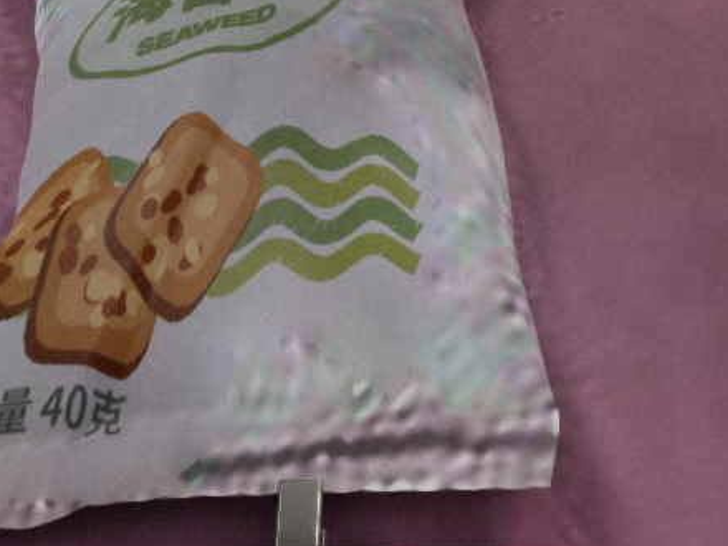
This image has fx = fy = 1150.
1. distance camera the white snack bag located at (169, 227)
Estimated at 195 mm.
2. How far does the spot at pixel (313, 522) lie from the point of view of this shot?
158 mm, roughly.
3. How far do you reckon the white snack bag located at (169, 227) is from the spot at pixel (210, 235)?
7 mm
